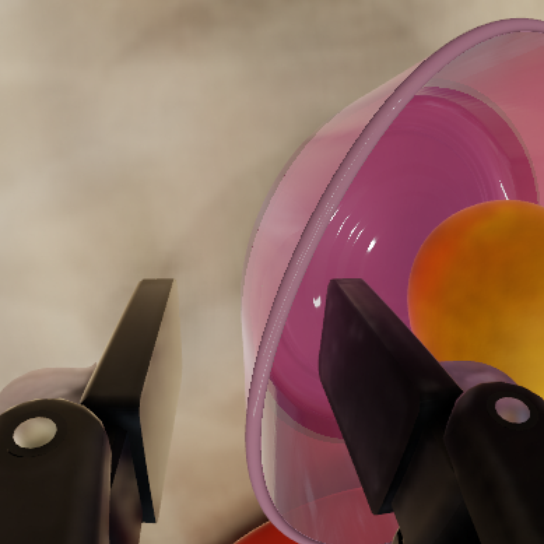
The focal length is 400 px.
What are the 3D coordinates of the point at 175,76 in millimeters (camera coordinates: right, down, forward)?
(-19, -41, 74)

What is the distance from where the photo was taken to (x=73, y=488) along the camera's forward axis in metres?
0.022

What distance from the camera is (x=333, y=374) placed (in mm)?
69

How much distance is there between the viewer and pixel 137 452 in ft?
0.122

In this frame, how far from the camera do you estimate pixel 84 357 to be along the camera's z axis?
0.088 meters

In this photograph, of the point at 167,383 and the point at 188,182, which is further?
the point at 188,182

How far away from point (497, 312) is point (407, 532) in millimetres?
50

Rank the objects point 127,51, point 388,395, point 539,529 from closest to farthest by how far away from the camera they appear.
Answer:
point 539,529, point 388,395, point 127,51

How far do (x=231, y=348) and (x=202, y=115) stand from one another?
0.058 metres

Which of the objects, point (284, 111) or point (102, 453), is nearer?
point (102, 453)

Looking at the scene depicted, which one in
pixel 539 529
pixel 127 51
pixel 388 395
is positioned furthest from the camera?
pixel 127 51

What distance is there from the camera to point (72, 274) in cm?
8.0

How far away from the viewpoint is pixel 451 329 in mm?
82

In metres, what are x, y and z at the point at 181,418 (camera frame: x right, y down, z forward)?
(-0.025, 0.041, 0.104)

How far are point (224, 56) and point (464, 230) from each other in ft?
0.216

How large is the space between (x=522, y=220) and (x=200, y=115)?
76 millimetres

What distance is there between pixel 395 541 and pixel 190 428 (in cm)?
7.6

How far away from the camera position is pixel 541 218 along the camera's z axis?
0.255 feet

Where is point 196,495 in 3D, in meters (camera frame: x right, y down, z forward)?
(-0.023, 0.076, 0.118)

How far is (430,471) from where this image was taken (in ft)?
0.123

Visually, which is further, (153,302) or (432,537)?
(153,302)

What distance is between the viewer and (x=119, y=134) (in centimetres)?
7.4

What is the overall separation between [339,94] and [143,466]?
0.086 meters
